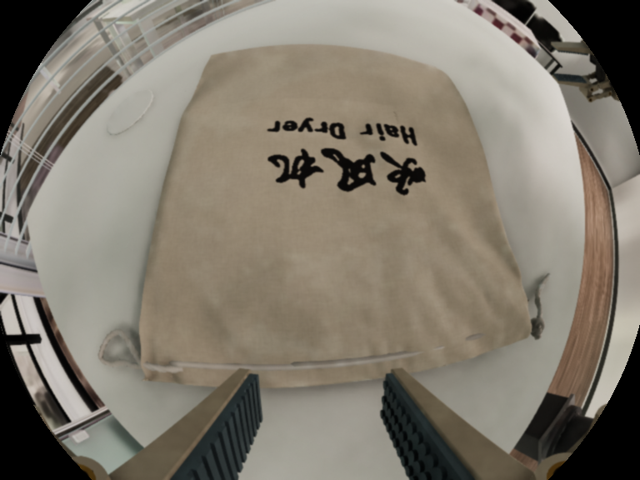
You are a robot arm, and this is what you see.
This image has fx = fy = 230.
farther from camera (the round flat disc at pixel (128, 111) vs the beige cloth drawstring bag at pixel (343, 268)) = the round flat disc
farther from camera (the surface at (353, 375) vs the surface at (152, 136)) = the surface at (152, 136)
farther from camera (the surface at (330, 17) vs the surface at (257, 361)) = the surface at (330, 17)
